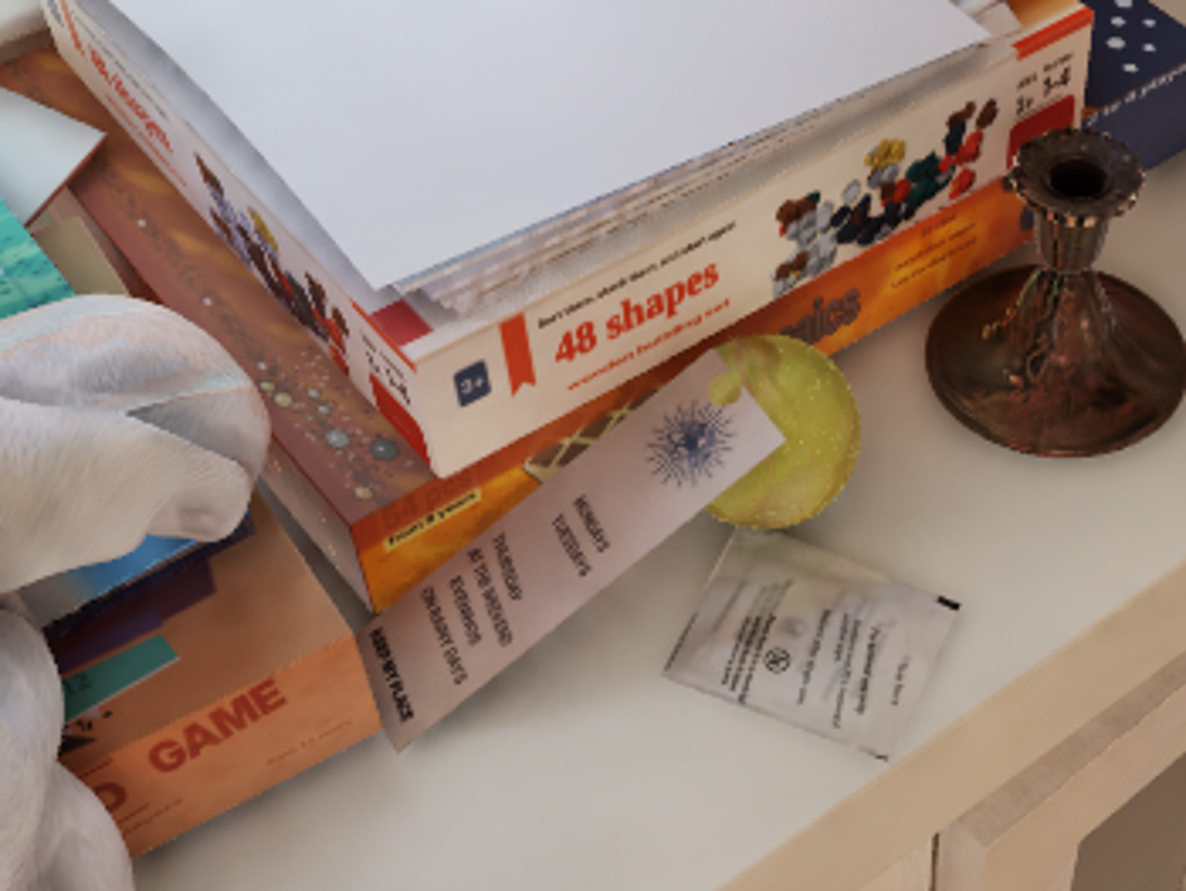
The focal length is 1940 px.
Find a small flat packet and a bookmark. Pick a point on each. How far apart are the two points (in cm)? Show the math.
Small flat packet: pixel (838, 638), depth: about 61.3 cm
Bookmark: pixel (438, 631), depth: about 60.2 cm
Offset in the image plane: about 12.4 cm
Depth offset = 61.3 - 60.2 = 1.1 cm
Straight-line distance = sqrt(offset in the image plane^2 + depth offset^2) = sqrt(12.4^2 + 1.1^2) = 12.4 cm
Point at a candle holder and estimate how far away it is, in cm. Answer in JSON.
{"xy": [1109, 381], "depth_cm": 67.7}
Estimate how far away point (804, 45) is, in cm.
61.7
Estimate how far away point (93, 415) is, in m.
0.51
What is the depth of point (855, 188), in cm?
62.7
